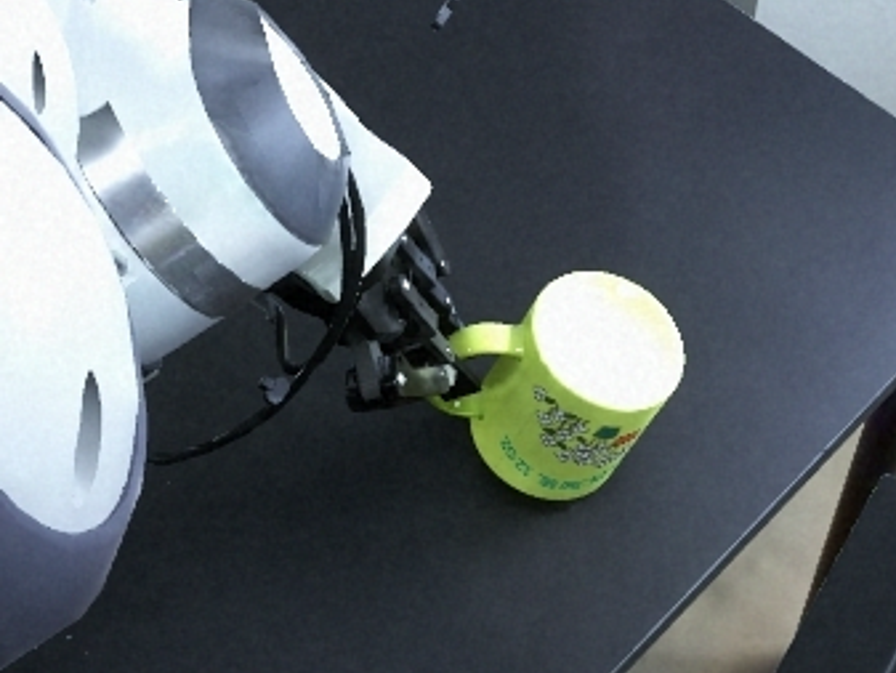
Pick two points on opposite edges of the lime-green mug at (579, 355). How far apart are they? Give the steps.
Actual size ≈ 12.4 cm
Edges: (481, 454), (645, 290)
Size in the image = √((645 - 481)² + (454 - 290)²) = 232 px
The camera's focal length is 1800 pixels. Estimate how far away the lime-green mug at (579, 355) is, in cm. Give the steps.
Depth = focal length × actual size / size in the image = 1800 × 12.4 / 232 = 96.2 cm
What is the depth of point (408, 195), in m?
0.727
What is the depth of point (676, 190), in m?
1.100
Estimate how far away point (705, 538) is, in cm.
96.6
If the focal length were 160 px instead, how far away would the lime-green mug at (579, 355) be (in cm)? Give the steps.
Depth = focal length × actual size / size in the image = 160 × 12.4 / 232 = 8.6 cm
